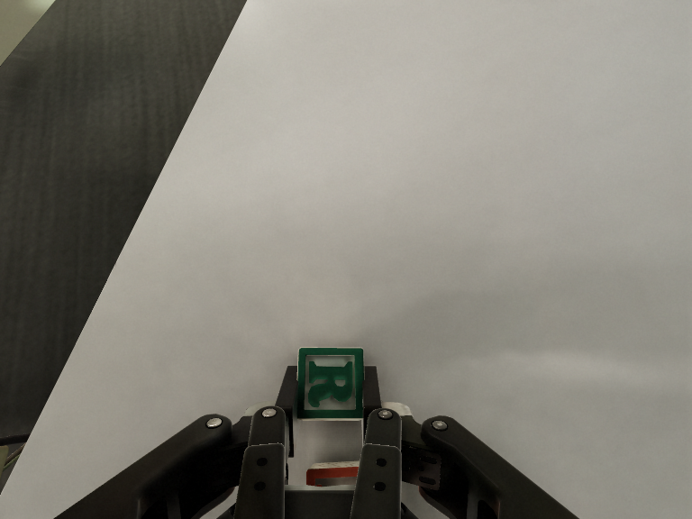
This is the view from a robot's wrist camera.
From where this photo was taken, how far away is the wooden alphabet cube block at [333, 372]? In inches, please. 7 in
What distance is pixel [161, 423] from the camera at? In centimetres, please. 19 cm
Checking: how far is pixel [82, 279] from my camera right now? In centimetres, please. 137 cm
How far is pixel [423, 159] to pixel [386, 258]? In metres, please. 0.08 m
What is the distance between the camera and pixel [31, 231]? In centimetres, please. 145 cm
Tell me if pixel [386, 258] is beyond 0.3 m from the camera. no
